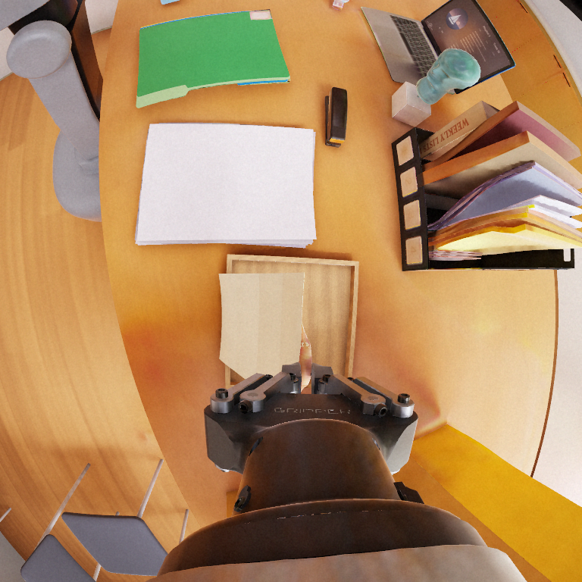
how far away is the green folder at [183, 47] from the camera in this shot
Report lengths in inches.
16.1 inches, roughly.
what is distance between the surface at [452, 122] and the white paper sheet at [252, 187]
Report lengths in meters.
Around 0.382 meters, point to point.
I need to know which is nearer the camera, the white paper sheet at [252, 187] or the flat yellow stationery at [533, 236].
The flat yellow stationery is the nearer one.
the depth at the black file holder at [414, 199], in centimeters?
Roughly 47.9 centimeters.
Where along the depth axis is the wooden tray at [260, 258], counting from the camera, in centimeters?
46.4 centimeters, roughly.
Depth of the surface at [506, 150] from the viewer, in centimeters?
Depth: 24.3 centimeters.
